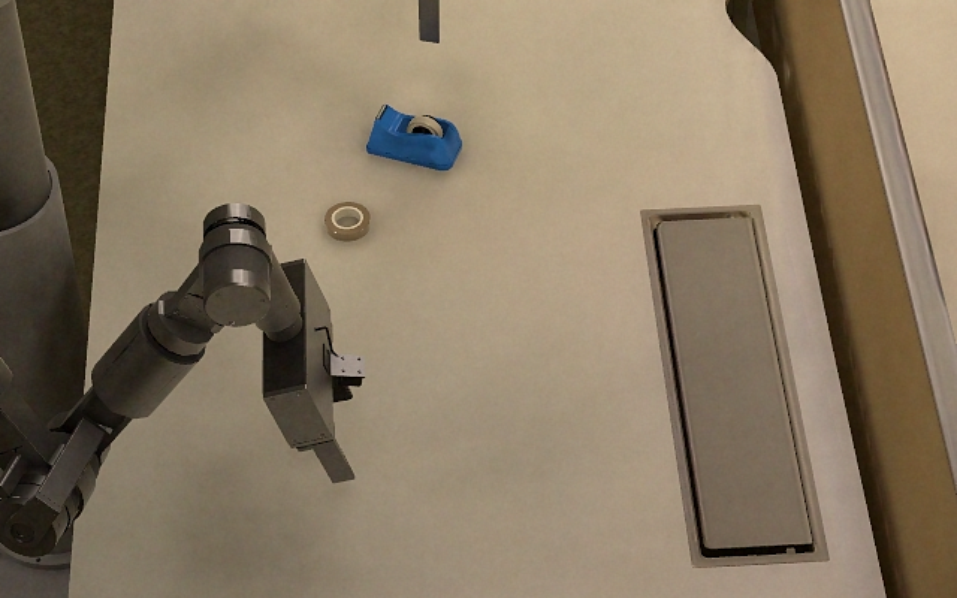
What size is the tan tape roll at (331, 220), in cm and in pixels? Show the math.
True size ≈ 5.2 cm
Edges: (324, 222), (370, 222)
Apparent size = 370 - 324 = 46 px
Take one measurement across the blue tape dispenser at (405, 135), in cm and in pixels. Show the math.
True size ≈ 10.8 cm
Edges: (372, 127), (461, 150)
Apparent size = √((461 - 372)² + (150 - 127)²) = 92 px
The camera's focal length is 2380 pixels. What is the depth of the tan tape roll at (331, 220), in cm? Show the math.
Distance from the camera = focal length · true size / apparent size = 2380 · 5.2 / 46 = 269.0 cm
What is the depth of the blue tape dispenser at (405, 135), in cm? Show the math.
Distance from the camera = focal length · true size / apparent size = 2380 · 10.8 / 92 = 279.4 cm
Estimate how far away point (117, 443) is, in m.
2.503
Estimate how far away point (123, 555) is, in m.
2.404
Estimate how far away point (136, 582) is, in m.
2.382
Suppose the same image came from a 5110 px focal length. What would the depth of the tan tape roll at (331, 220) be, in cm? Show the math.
Distance from the camera = focal length · true size / apparent size = 5110 · 5.2 / 46 = 577.7 cm
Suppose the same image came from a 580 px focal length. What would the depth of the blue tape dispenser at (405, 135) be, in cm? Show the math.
Distance from the camera = focal length · true size / apparent size = 580 · 10.8 / 92 = 68.1 cm
